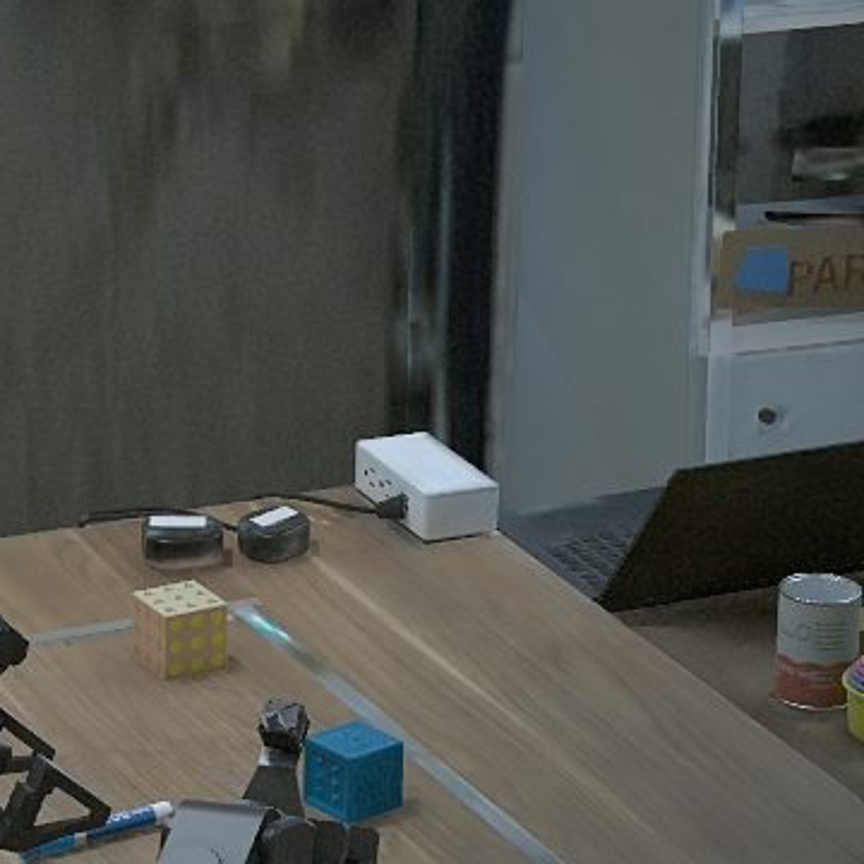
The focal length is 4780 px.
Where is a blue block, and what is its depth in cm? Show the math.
Position in the image: (358, 752)
Edge pixels: (302, 772), (402, 772)
Apparent size = 402 - 302 = 100 px
Real size ≈ 7.5 cm
Distance from the camera = focal length · real size / apparent size = 4780 · 7.5 / 100 = 358.5 cm
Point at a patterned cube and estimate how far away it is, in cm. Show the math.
Position in the image: (166, 646)
Edge pixels: (132, 631), (228, 631)
Apparent size = 228 - 132 = 96 px
Real size ≈ 7.8 cm
Distance from the camera = focal length · real size / apparent size = 4780 · 7.8 / 96 = 388.4 cm
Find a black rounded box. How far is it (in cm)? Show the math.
Position in the image: (188, 548)
Edge pixels: (142, 542), (223, 542)
Apparent size = 223 - 142 = 81 px
Real size ≈ 6.8 cm
Distance from the camera = focal length · real size / apparent size = 4780 · 6.8 / 81 = 401.3 cm
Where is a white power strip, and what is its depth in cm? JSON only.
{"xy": [471, 512], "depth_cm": 406.9}
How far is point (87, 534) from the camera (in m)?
4.09
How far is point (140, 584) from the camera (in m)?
3.98
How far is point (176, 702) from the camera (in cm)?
375.5
